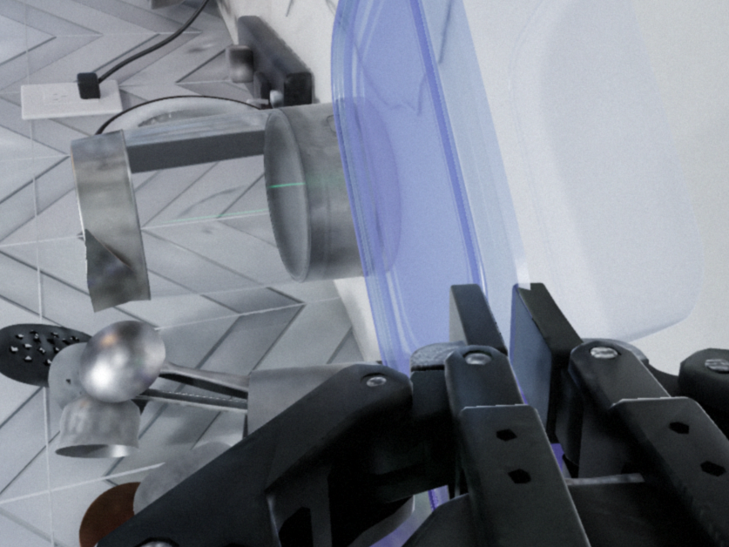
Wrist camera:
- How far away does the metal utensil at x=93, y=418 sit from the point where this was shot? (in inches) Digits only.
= 20.7
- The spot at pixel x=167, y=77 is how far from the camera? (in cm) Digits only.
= 102.3
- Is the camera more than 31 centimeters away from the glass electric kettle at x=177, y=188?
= Yes.
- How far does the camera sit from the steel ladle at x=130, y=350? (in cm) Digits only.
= 53.1
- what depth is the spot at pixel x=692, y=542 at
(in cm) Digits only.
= 7.8
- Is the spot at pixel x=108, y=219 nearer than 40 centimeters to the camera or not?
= No.
